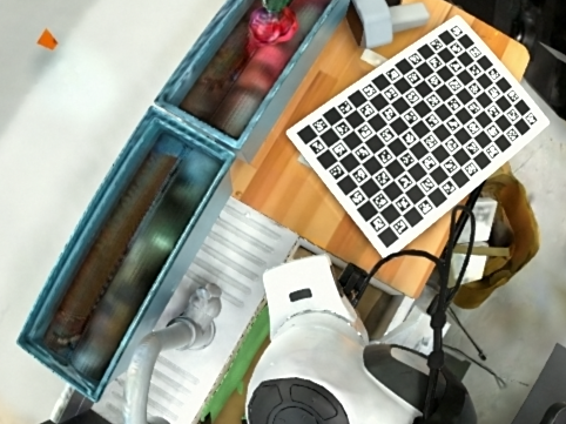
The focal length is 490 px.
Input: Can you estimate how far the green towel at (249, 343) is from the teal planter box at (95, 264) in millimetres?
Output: Roughly 262 mm
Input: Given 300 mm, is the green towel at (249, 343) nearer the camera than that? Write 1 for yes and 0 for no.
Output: 0
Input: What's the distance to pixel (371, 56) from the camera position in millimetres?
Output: Roughly 630 mm
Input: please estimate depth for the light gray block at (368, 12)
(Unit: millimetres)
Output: Roughly 560 mm
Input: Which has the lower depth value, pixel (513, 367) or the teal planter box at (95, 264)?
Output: The teal planter box at (95, 264)
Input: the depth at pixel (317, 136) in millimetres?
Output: Roughly 603 mm
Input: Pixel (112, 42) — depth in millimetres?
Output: Roughly 1297 mm
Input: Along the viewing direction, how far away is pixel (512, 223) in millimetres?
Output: Roughly 1071 mm
